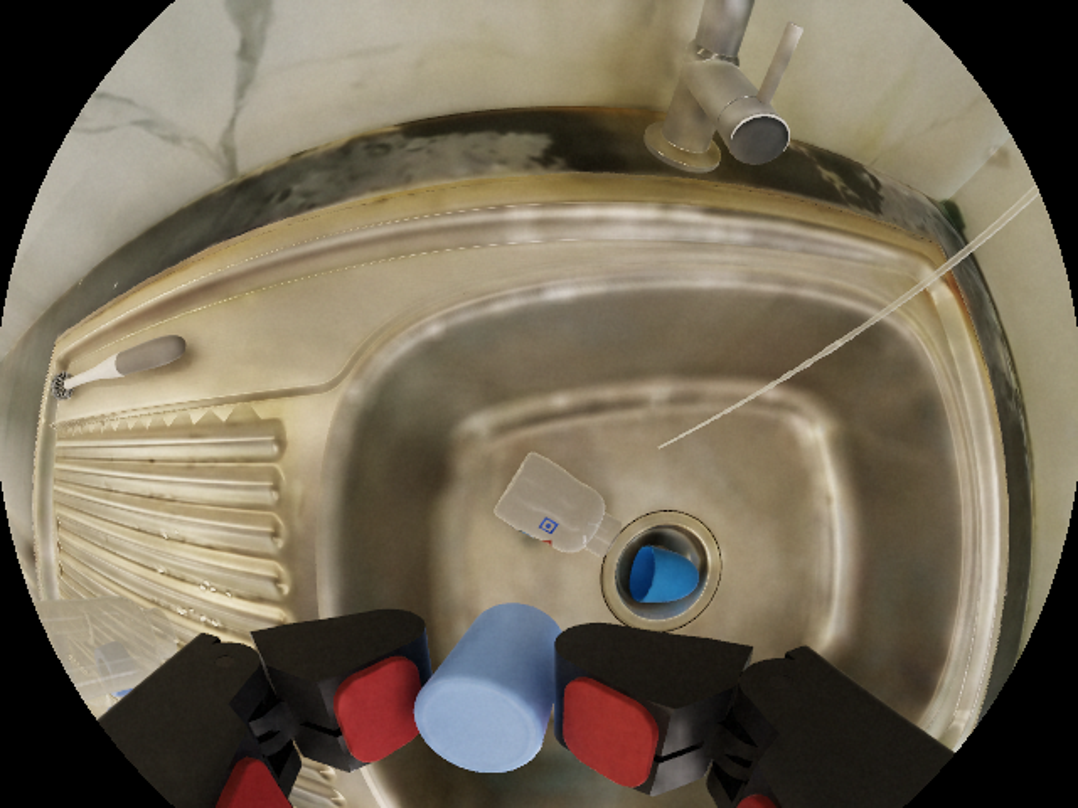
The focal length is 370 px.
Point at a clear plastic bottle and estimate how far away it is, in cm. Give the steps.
Position in the image: (561, 514)
Edges: (545, 541), (581, 482)
Apparent span = √((581 - 545)² + (541 - 482)²) = 69 px
Actual span ≈ 5.2 cm
Depth = focal length · actual span / apparent span = 370 · 5.2 / 69 = 27.9 cm
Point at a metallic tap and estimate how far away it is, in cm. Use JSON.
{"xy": [720, 32], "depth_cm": 9.1}
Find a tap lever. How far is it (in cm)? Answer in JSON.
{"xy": [765, 93], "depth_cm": 8.8}
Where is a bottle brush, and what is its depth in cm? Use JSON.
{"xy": [145, 354], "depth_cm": 14.4}
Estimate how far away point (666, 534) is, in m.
0.332
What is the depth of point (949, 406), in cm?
15.5
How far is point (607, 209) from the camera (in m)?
0.162
